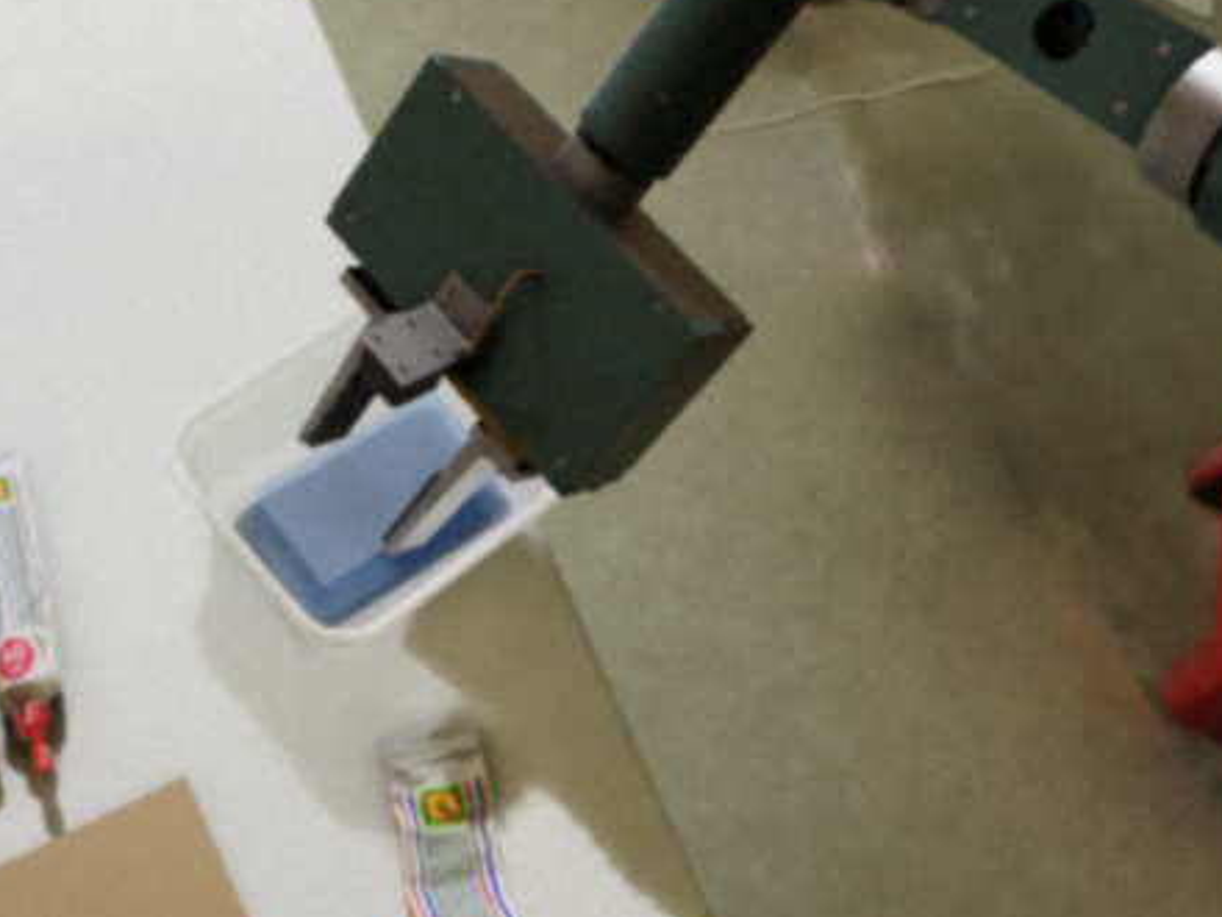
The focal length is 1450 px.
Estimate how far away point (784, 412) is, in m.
1.617
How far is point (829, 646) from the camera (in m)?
1.470
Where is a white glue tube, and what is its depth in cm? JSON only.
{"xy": [448, 771], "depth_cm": 56.5}
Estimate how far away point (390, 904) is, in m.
0.543
